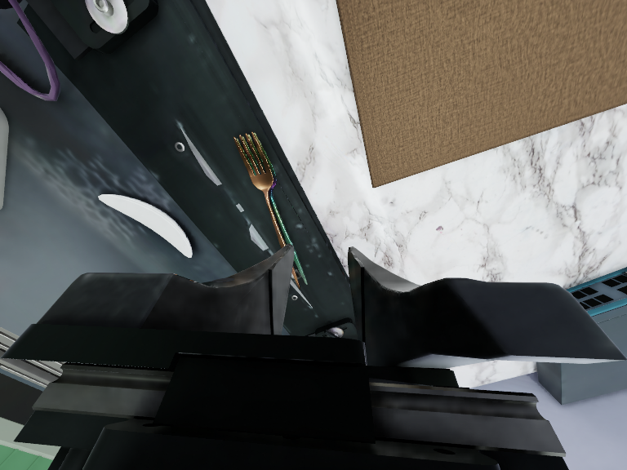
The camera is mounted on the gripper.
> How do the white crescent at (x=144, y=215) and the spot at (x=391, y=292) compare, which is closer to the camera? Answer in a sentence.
Looking at the white crescent at (x=144, y=215) and the spot at (x=391, y=292), the camera sits closer to the spot at (x=391, y=292).
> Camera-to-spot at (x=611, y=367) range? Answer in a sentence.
From the lens, the spot at (x=611, y=367) is about 12.7 inches away.
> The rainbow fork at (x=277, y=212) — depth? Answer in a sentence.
The image puts the rainbow fork at (x=277, y=212) at a depth of 8.7 inches.
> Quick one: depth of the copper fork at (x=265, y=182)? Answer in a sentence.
Looking through the camera, the copper fork at (x=265, y=182) is about 8.3 inches away.
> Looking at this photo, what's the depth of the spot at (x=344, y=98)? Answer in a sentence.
The estimated depth of the spot at (x=344, y=98) from the camera is 7.2 inches.
